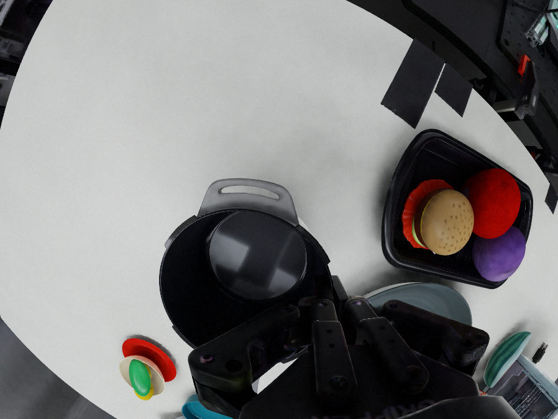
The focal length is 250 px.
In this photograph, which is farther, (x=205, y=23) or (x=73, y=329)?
(x=73, y=329)

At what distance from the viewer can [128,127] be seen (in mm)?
250

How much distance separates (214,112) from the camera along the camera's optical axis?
0.25 meters

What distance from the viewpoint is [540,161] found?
0.28m

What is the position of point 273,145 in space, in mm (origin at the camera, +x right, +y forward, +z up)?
(-5, 252, 66)

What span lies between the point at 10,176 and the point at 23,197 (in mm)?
66

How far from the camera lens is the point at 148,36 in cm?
22.9

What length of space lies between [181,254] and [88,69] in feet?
0.99

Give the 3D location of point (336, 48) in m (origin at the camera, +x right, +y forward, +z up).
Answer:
(0.063, 0.230, 0.177)

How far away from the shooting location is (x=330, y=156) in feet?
0.83

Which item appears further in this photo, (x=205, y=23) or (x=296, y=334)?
(x=205, y=23)

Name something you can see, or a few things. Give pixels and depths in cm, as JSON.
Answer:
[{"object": "green striped watermelon toy", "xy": [516, 340], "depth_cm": 26.2}, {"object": "green oval toy", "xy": [138, 377], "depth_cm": 26.3}, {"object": "toy hamburger", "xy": [427, 212], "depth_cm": 20.6}]

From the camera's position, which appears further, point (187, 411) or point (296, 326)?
point (187, 411)

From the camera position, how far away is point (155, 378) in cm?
30.5

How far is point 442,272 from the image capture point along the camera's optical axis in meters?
0.24

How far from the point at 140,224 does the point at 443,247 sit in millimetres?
335

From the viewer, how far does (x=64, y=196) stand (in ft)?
0.88

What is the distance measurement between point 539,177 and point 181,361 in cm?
63.7
